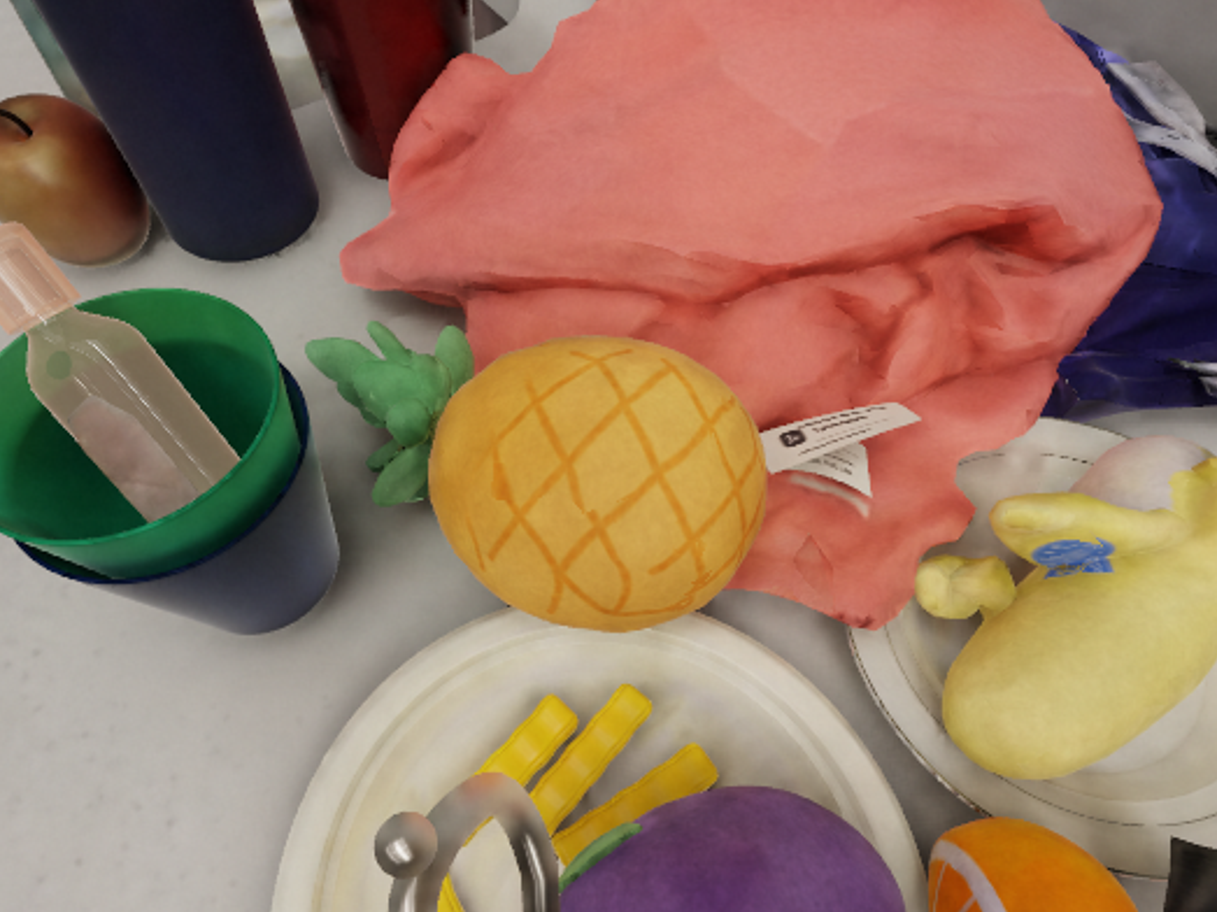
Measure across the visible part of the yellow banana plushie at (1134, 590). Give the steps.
Physical size ~ 6.9 cm
Edge pixels: (1080, 477), (1185, 697)
Size in the image = sqrt((1185 - 1080)**2 + (697 - 477)**2) = 244 px
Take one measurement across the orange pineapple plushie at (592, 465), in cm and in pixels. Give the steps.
Physical size ~ 8.1 cm
Edge pixels: (553, 623), (624, 337)
Size in the image = sqrt((624 - 553)**2 + (623 - 337)**2) = 295 px
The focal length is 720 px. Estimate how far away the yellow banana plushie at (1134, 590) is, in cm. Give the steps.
Depth = focal length * physical size / size in the image = 720 * 6.9 / 244 = 20.4 cm
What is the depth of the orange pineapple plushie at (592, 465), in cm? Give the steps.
Depth = focal length * physical size / size in the image = 720 * 8.1 / 295 = 19.8 cm
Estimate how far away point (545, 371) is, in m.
0.192
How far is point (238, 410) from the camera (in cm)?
22.7
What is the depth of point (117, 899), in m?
0.213
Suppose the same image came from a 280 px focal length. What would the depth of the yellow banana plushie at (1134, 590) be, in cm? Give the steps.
Depth = focal length * physical size / size in the image = 280 * 6.9 / 244 = 7.9 cm
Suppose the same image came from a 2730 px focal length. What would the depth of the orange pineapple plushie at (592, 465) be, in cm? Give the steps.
Depth = focal length * physical size / size in the image = 2730 * 8.1 / 295 = 75.0 cm
